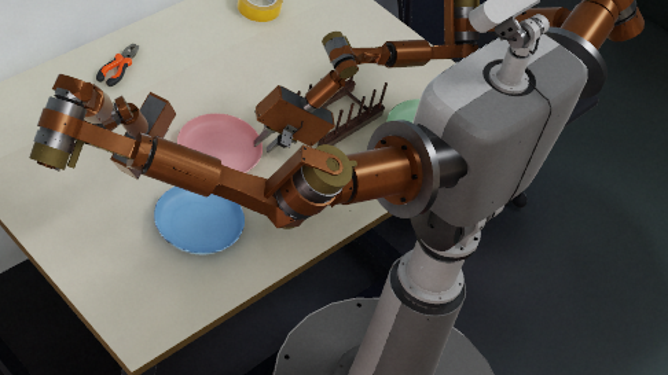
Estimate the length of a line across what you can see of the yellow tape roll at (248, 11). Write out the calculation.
True size ≈ 11.6 cm
Edges: (237, 2), (283, 2)
Size in pixels = 283 - 237 = 46 px
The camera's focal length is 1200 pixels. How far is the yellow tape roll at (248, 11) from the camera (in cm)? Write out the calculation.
Distance = focal length · true size / size in pixels = 1200 · 11.6 / 46 = 302.6 cm
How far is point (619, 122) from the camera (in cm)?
399.1
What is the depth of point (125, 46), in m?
2.944
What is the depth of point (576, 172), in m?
3.815
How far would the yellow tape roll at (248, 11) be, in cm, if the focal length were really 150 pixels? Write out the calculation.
Distance = focal length · true size / size in pixels = 150 · 11.6 / 46 = 37.8 cm
